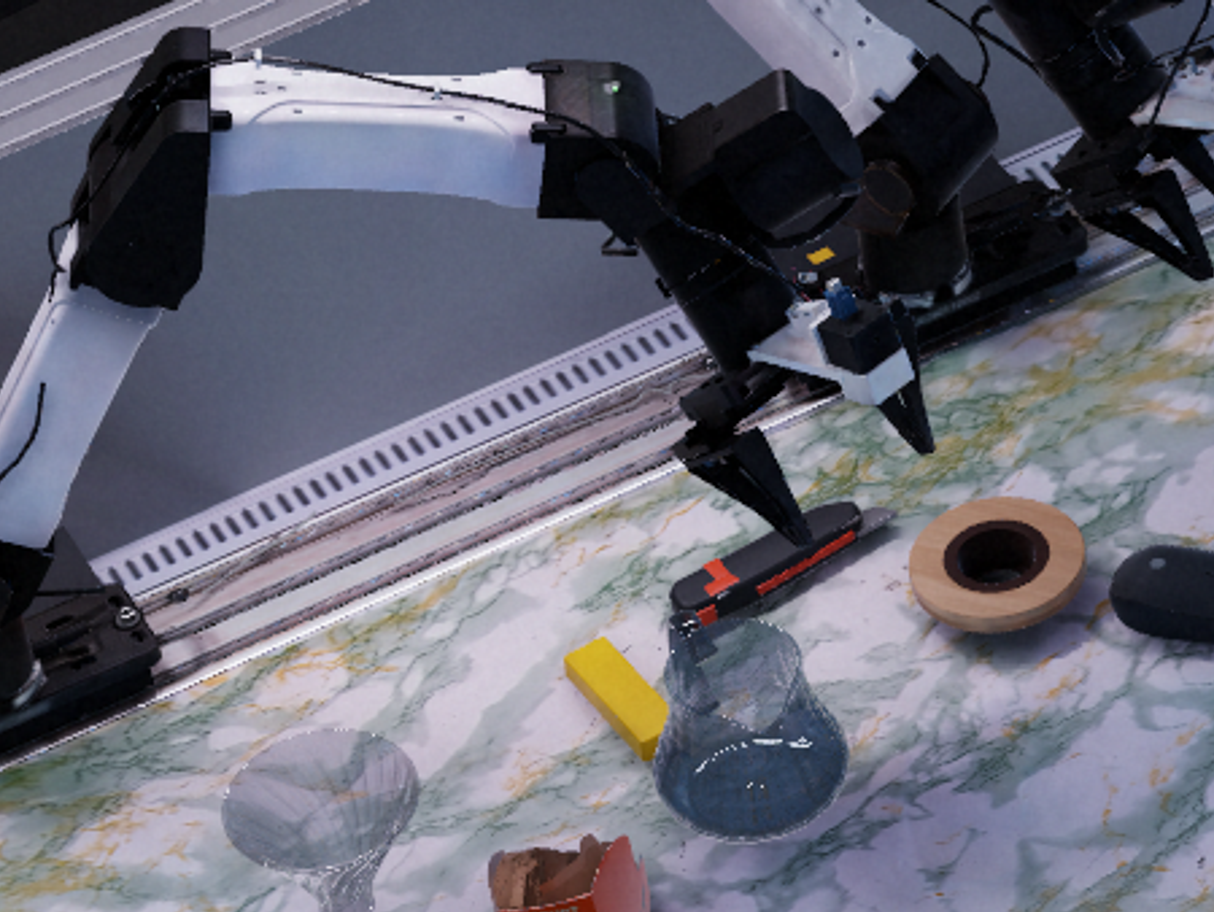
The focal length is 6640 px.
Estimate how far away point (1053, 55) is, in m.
3.702
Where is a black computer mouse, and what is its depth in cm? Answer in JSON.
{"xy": [1188, 603], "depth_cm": 370.1}
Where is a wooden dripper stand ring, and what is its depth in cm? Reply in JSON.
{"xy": [942, 570], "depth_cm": 375.9}
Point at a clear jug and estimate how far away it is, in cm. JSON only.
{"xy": [756, 710], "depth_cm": 372.8}
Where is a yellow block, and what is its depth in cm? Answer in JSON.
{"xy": [611, 667], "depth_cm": 377.0}
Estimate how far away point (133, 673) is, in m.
3.837
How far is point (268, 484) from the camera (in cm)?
396.1
